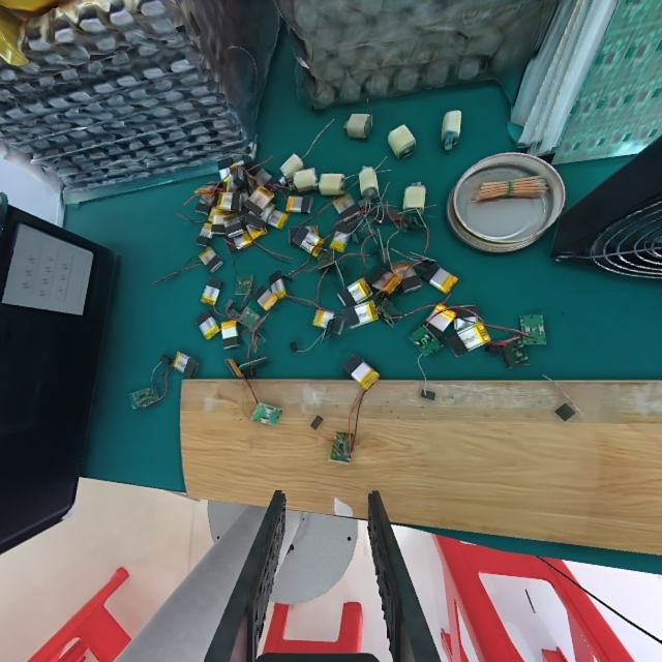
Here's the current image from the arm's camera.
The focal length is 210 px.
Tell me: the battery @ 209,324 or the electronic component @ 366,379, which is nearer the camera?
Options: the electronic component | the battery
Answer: the electronic component
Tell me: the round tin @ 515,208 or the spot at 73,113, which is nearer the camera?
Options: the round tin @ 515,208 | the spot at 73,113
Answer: the round tin @ 515,208
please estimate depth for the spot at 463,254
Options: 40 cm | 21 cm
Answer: 21 cm
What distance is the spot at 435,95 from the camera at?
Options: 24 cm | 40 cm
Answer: 24 cm
